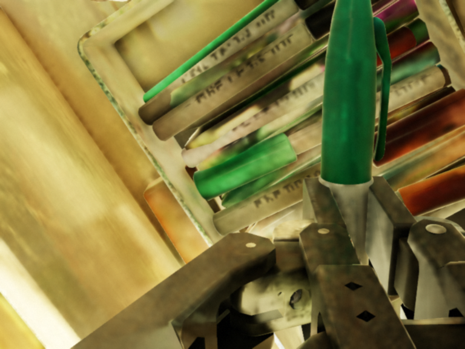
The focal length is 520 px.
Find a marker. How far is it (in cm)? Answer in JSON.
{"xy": [181, 114], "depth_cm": 25.1}
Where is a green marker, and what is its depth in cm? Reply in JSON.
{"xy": [275, 156], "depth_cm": 26.1}
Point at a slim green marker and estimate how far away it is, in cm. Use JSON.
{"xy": [240, 25], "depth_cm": 24.9}
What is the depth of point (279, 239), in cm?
13.3
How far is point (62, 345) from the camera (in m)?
0.182
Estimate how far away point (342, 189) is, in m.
0.154
